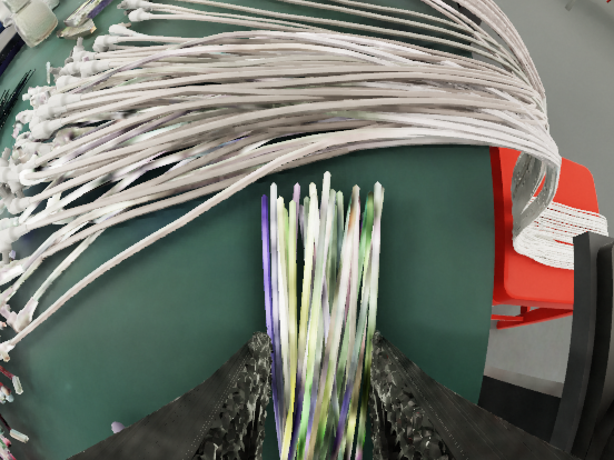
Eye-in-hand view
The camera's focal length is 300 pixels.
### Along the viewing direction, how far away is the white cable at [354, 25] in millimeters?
139 millimeters

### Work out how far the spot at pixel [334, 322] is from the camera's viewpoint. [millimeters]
89 millimeters

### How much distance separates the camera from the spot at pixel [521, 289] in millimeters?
374 millimeters

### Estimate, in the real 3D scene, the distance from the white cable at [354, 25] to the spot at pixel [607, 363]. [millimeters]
212 millimeters

